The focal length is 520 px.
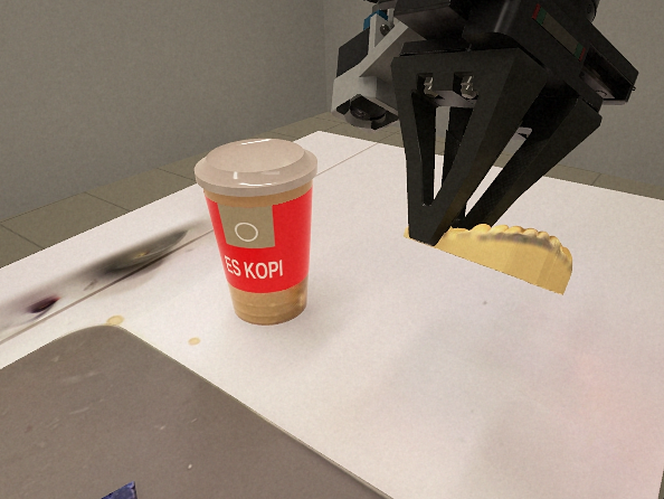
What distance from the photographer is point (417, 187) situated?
221mm

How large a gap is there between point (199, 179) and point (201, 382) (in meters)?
0.135

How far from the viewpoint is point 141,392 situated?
0.345 meters

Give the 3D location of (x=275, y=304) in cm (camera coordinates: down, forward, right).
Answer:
(4.1, 39.1, -4.2)

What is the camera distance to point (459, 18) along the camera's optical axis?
7.27 inches

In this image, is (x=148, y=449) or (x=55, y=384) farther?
(x=55, y=384)

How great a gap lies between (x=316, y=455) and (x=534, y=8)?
0.806ft

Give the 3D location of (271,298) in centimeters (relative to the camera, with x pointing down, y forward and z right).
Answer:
(3.6, 38.7, -4.5)

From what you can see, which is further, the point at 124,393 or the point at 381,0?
the point at 124,393

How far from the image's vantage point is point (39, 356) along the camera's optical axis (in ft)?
1.244

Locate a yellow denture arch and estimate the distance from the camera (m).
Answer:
(523, 263), 0.193 m

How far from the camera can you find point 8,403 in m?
0.341

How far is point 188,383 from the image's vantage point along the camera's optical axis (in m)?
0.351

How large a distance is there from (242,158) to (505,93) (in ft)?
0.735

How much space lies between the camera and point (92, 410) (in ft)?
1.094

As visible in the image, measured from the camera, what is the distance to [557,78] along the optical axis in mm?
193

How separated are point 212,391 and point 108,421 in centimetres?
6.4

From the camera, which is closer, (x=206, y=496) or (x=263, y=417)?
(x=206, y=496)
